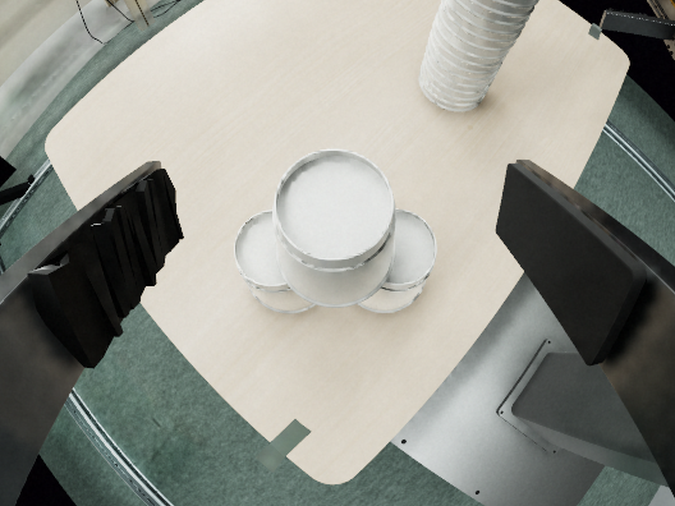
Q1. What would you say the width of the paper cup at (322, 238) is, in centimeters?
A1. 6.2cm or so.

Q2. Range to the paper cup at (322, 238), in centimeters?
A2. It's about 17.8cm away.

